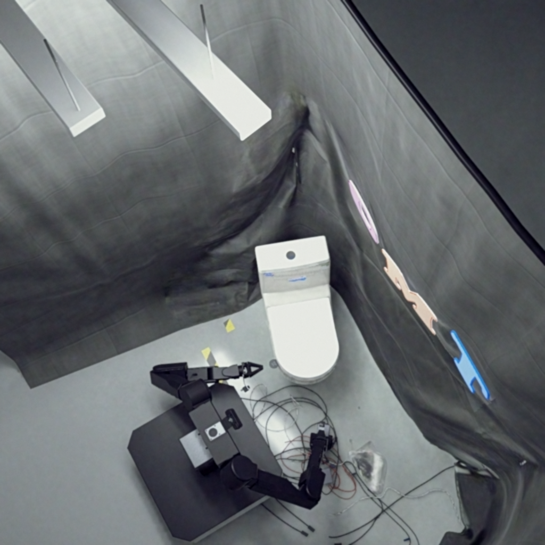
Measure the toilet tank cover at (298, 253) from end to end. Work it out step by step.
Physical span ≈ 34.0 cm
Edges: (257, 261), (327, 249)
Span in the image = sqrt((327 - 257)^2 + (261 - 249)^2) = 71 px
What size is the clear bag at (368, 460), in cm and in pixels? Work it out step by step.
Physical span ≈ 21.7 cm
Edges: (360, 447), (384, 484)
Span in the image = sqrt((384 - 360)^2 + (484 - 447)^2) = 44 px
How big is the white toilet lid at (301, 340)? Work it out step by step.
Physical span ≈ 39.5 cm
Edges: (295, 303), (308, 379)
Span in the image = sqrt((308 - 295)^2 + (379 - 303)^2) = 77 px
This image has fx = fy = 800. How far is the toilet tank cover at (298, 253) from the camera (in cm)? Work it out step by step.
Distance = focal length * physical span / span in the image = 800 * 34.0 / 71 = 383.1 cm
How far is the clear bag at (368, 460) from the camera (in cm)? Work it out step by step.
Distance = focal length * physical span / span in the image = 800 * 21.7 / 44 = 394.5 cm
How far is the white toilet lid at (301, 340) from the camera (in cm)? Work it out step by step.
Distance = focal length * physical span / span in the image = 800 * 39.5 / 77 = 410.4 cm
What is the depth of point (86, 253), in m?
3.483
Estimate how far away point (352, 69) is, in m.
2.583
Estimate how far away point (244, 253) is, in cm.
410.6
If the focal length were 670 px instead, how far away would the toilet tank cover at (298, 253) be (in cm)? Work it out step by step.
Distance = focal length * physical span / span in the image = 670 * 34.0 / 71 = 320.8 cm
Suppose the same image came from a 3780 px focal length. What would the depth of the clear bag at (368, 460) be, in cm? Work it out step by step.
Distance = focal length * physical span / span in the image = 3780 * 21.7 / 44 = 1864.2 cm
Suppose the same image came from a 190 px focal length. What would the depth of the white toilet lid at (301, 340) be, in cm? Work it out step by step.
Distance = focal length * physical span / span in the image = 190 * 39.5 / 77 = 97.5 cm
